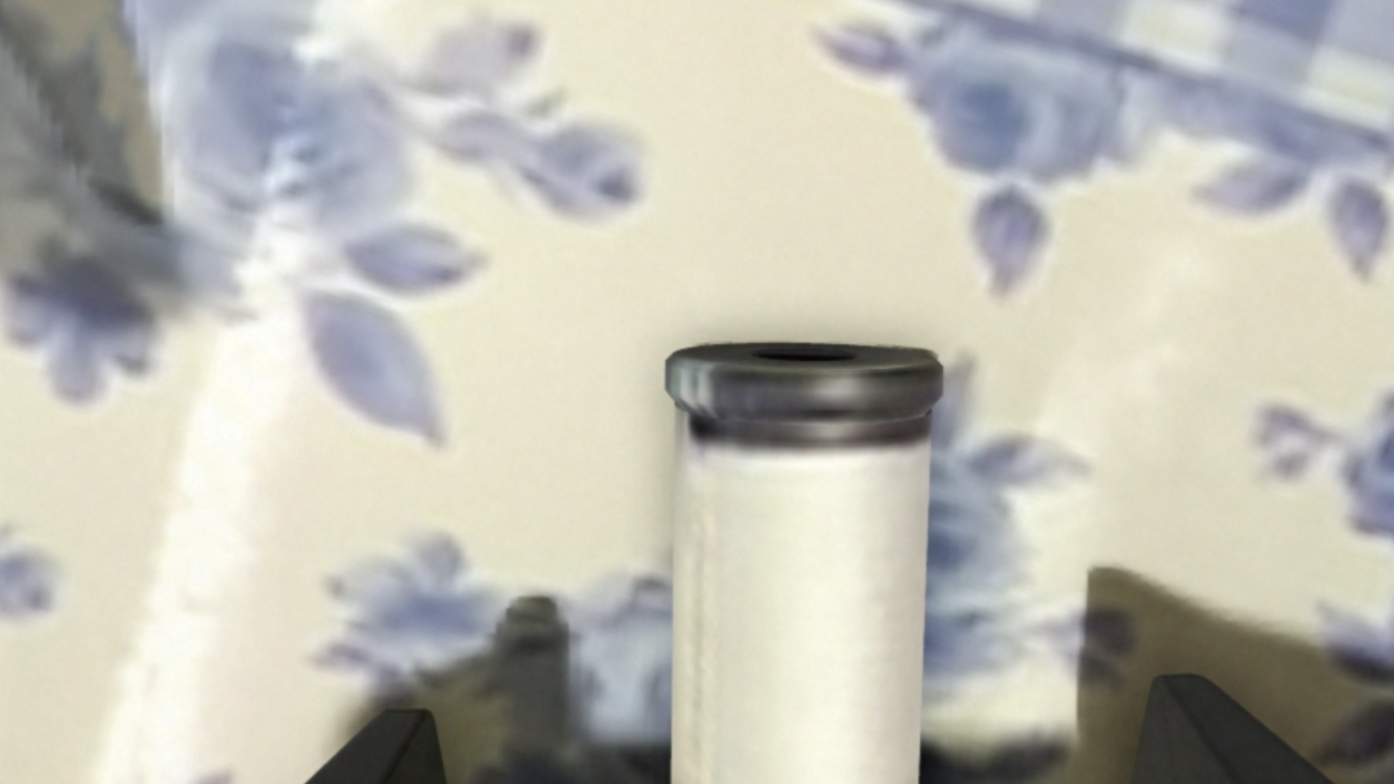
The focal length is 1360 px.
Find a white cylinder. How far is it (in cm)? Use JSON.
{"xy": [803, 758], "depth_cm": 9.5}
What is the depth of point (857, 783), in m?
0.096
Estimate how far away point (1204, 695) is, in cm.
7.8
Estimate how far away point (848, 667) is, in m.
0.095
